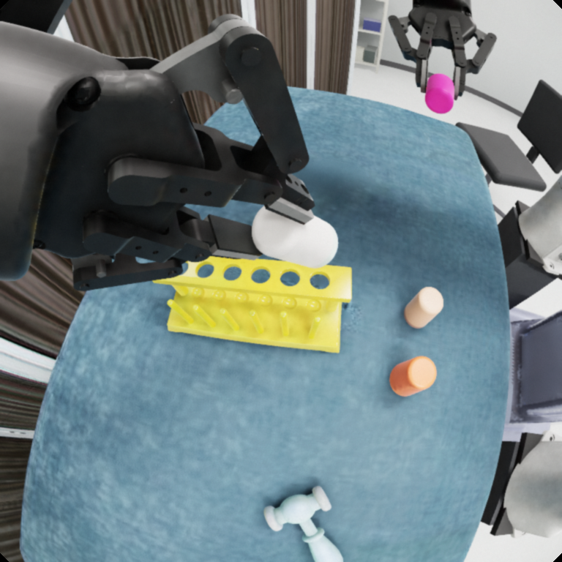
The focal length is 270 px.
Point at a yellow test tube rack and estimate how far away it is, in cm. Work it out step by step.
Location: (288, 315)
Opposite edges: (175, 293), (341, 309)
Span in the image = √((341 - 175)² + (309 - 293)²) = 167 px
Real span ≈ 22.6 cm
Distance from the camera = focal length × real span / span in the image = 270 × 22.6 / 167 = 36.5 cm
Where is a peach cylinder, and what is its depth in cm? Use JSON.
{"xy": [428, 296], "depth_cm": 30.2}
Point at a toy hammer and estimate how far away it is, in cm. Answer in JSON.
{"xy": [299, 509], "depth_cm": 21.9}
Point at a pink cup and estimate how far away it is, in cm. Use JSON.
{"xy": [440, 105], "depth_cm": 19.0}
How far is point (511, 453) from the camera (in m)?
0.244
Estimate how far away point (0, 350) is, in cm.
24.8
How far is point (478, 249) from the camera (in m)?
0.393
